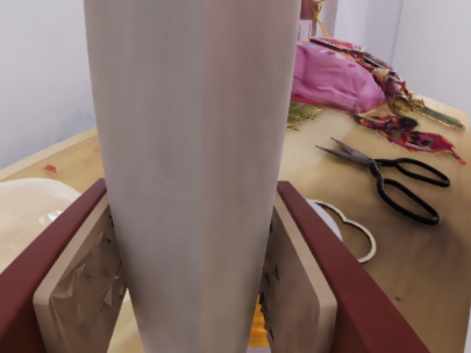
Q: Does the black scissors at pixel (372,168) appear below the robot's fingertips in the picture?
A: No
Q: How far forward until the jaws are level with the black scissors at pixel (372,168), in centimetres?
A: Approximately 22.7 centimetres
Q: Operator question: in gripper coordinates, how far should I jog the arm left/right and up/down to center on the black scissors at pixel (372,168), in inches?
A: 6.4 inches to the right, 1.9 inches down
